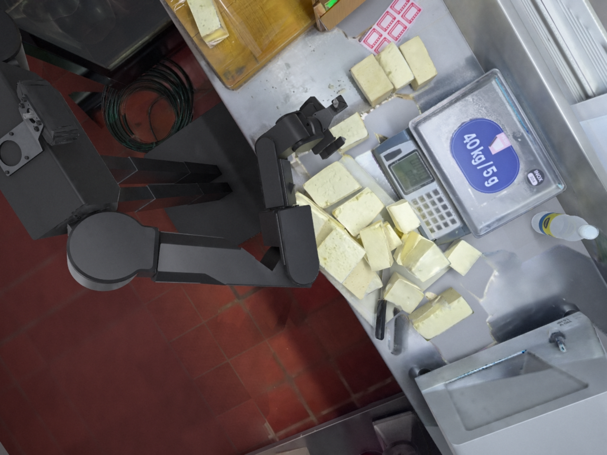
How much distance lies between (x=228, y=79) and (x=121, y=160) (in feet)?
1.222

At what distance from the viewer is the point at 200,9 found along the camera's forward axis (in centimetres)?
96.1

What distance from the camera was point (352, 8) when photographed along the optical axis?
92.1 centimetres

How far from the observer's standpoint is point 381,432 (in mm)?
1786

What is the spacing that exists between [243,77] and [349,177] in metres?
0.418

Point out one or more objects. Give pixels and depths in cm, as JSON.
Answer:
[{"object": "weighing scale", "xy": [470, 133], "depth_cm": 90.3}, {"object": "cheese block", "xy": [391, 236], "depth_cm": 98.8}]

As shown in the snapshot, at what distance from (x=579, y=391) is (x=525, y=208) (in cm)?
42.0

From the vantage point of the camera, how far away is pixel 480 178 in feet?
2.996

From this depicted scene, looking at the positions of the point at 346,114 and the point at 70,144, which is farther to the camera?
the point at 346,114

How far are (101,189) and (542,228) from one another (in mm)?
1025

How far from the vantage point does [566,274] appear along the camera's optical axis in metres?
1.024

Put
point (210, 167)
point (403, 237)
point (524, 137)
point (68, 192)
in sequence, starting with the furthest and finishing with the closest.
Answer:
point (210, 167)
point (403, 237)
point (524, 137)
point (68, 192)

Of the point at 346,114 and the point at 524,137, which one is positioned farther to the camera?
the point at 346,114

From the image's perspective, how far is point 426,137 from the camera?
917mm

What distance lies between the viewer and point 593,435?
2.542ft

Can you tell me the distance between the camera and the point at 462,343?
1085 millimetres

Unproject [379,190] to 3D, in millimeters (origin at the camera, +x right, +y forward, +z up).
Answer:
(219, 1048, 107)

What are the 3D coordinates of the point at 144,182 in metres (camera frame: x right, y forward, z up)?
(-0.508, 1.166, 0.145)
